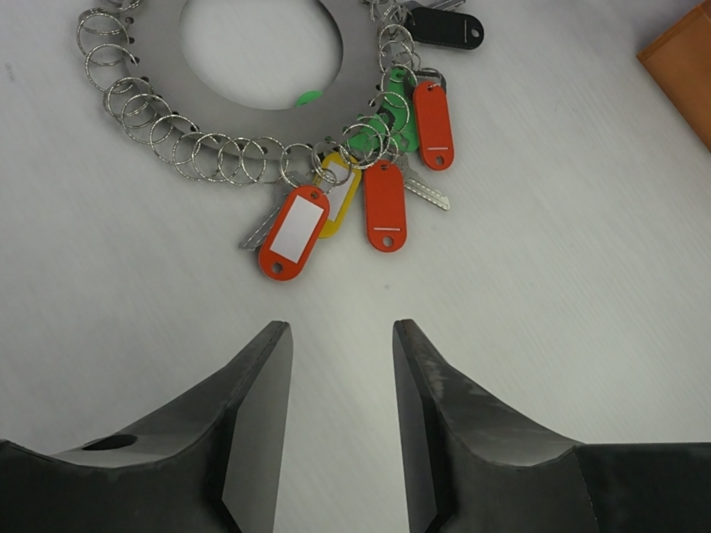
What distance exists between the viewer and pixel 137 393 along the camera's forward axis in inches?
8.87

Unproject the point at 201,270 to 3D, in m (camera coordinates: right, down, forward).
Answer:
(-0.072, 0.002, 0.246)

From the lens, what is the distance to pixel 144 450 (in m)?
0.069

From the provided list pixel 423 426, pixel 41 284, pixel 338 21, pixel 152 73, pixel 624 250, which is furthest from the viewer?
pixel 624 250

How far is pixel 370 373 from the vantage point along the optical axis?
25.5 cm

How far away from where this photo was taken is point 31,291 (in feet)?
0.737

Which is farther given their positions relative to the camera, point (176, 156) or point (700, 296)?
point (700, 296)

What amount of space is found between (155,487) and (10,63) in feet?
0.857

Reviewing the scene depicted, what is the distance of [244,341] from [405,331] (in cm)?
12.8

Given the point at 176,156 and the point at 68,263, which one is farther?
the point at 176,156

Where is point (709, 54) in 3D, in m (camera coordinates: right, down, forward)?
(0.218, -0.131, 0.328)

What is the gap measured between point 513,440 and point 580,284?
256 mm

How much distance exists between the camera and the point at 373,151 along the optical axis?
28.5 centimetres

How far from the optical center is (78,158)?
0.801 feet

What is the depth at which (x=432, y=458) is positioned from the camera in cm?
8.3

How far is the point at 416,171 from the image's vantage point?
29.2 cm

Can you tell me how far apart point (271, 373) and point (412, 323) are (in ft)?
0.136
